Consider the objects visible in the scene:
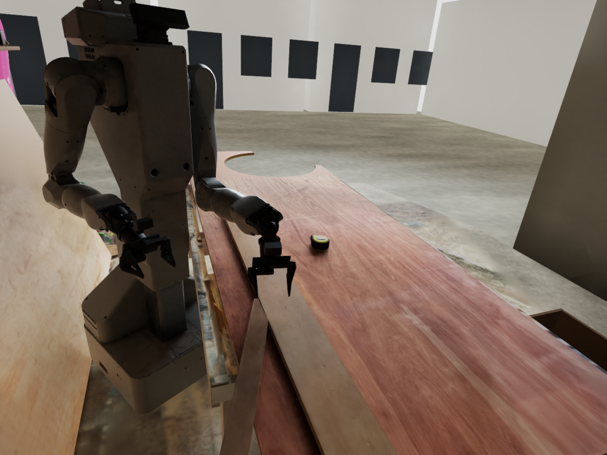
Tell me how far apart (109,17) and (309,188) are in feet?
3.877

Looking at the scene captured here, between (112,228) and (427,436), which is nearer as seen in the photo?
(427,436)

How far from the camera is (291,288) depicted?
1121 millimetres

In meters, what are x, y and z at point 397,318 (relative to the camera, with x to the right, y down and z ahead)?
(0.266, 0.256, 1.056)

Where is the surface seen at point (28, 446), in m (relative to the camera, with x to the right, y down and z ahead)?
(-0.856, 0.681, 1.164)

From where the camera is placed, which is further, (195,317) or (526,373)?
(195,317)

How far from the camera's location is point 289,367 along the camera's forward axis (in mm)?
839

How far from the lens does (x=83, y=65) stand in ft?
3.582

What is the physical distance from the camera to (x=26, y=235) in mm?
1643

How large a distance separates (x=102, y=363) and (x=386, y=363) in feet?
4.353

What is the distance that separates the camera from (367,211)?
1795 millimetres

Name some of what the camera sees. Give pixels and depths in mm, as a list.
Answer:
- light brown wooden board [326, 399]: 766 mm

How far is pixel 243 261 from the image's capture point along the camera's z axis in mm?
1253

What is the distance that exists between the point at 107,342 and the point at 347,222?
1.147 metres

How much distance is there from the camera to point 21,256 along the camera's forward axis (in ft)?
5.047

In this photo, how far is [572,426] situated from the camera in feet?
2.519

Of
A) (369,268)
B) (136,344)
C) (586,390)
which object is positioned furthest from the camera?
(136,344)

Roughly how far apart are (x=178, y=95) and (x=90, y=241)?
5.150ft
